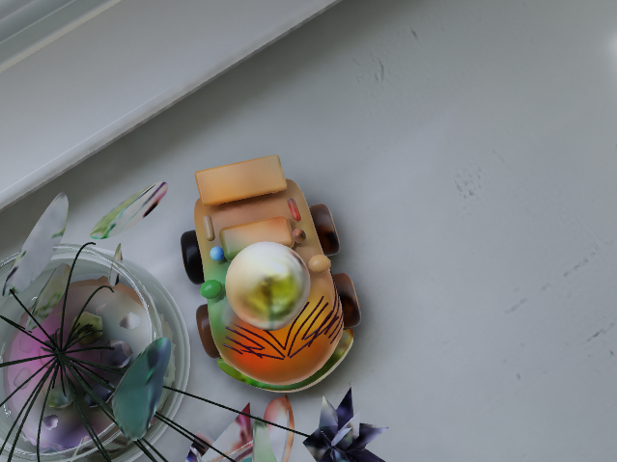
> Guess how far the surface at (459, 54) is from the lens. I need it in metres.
~0.530m
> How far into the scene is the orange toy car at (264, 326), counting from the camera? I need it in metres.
~0.428m
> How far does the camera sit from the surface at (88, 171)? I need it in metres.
~0.506m
